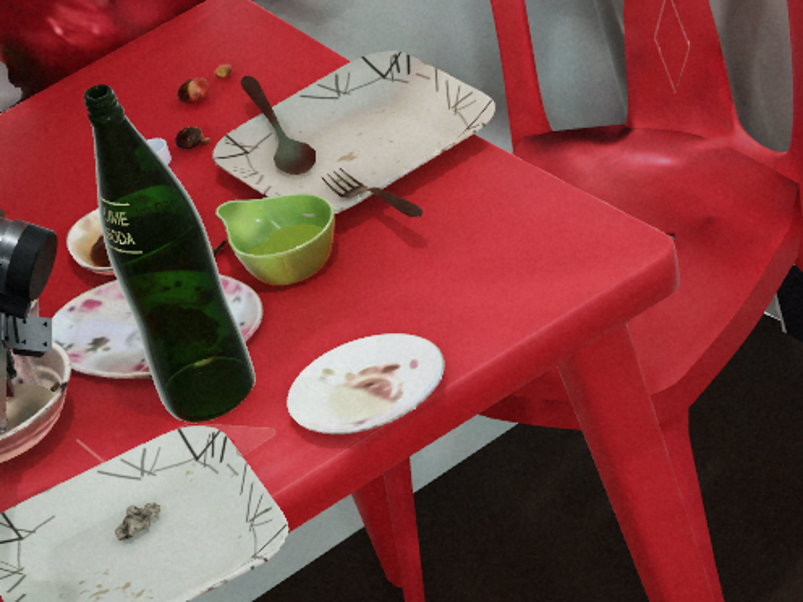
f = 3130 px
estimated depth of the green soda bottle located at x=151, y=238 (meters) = 2.37
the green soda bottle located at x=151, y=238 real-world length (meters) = 0.29
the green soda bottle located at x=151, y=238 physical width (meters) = 0.08
